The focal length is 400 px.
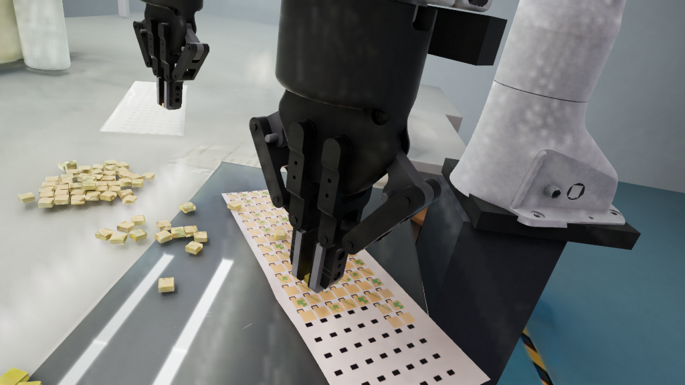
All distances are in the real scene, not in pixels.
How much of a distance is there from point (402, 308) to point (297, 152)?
166 millimetres

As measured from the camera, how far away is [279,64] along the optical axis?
19.0 centimetres

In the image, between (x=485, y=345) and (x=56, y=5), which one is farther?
(x=56, y=5)

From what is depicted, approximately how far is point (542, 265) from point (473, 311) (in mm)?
110

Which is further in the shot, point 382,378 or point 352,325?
point 352,325

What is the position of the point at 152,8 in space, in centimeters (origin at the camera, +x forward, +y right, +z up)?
(48.1, -23.1, 22.3)

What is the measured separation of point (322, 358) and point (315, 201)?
0.10 m

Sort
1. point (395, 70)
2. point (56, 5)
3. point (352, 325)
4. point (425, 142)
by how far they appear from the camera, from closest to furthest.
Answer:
1. point (395, 70)
2. point (352, 325)
3. point (56, 5)
4. point (425, 142)

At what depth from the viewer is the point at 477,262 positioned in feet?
1.69

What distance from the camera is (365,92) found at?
0.18 metres

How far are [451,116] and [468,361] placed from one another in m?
1.30

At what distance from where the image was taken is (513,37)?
45.6cm

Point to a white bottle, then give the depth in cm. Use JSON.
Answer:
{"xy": [41, 34], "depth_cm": 72.2}

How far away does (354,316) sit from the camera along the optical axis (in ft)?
0.98

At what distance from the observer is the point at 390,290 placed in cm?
33.4

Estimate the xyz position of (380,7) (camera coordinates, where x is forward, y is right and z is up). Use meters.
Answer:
(0.160, 0.015, 0.075)

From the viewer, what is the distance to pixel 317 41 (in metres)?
0.17

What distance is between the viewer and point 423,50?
0.18 metres
